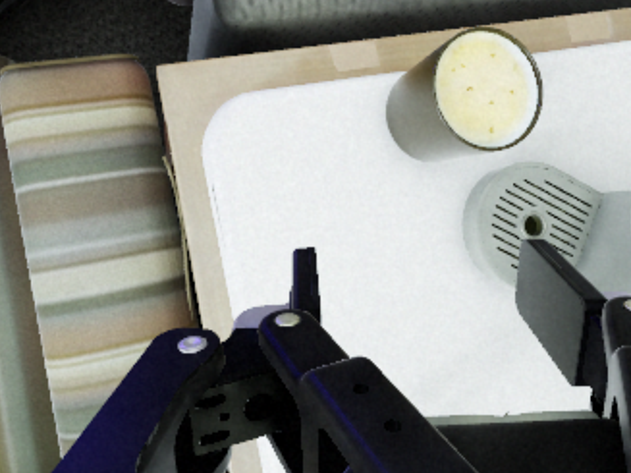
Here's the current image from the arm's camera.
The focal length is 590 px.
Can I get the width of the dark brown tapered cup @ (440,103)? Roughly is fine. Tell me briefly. Something like 9 cm.
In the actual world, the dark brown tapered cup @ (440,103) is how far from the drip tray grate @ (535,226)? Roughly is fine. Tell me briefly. Roughly 17 cm in a straight line.
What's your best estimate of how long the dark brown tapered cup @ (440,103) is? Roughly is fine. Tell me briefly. My estimate is 12 cm.
